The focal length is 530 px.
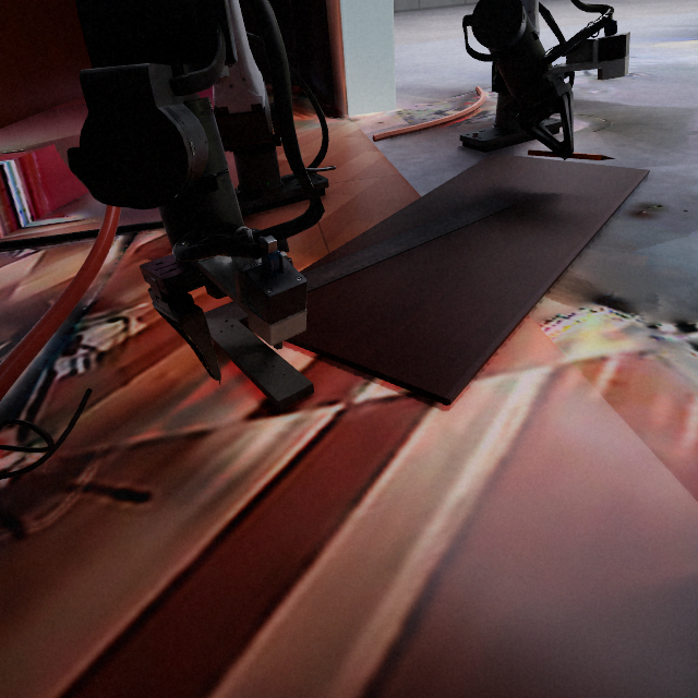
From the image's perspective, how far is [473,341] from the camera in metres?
0.45

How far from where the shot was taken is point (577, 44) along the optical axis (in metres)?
0.62

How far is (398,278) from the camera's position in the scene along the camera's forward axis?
0.56m

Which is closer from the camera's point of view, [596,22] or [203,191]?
[203,191]

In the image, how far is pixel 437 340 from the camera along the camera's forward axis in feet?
1.50

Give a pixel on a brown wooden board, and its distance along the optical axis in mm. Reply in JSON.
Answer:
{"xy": [496, 265], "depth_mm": 563}

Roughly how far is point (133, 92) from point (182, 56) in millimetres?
86

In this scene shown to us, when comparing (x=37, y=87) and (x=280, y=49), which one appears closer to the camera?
(x=280, y=49)

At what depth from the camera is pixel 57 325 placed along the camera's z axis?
0.51 meters

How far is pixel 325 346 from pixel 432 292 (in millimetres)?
132

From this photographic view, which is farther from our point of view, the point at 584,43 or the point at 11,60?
the point at 11,60

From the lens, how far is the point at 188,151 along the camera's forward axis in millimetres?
285

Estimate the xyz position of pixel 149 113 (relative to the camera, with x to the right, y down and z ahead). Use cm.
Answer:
(-10.3, -12.2, 27.3)

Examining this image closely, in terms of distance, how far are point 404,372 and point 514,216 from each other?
0.35 meters

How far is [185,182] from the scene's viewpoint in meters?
0.30

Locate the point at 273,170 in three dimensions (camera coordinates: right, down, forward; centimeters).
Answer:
(-10.9, -25.7, 75.7)

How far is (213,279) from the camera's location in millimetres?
360

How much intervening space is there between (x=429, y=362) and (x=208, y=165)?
8.82 inches
